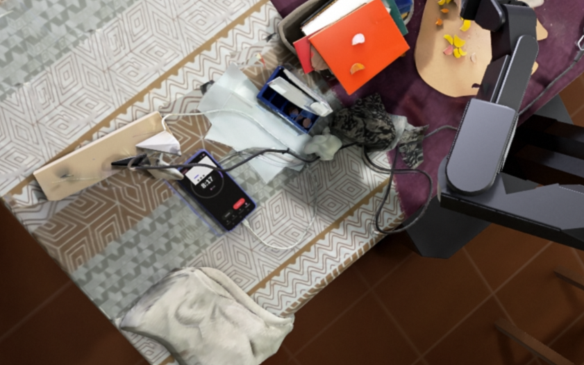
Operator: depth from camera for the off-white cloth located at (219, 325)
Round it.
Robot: The depth is 1.6 metres.
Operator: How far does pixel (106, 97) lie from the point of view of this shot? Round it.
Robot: Roughly 1.5 metres from the viewpoint.
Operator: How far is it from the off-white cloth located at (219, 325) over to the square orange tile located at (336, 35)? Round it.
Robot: Just about 0.6 metres.
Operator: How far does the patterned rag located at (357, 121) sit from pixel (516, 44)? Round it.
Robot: Just about 0.4 metres.
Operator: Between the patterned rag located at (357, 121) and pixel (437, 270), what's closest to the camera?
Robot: I'd say the patterned rag located at (357, 121).
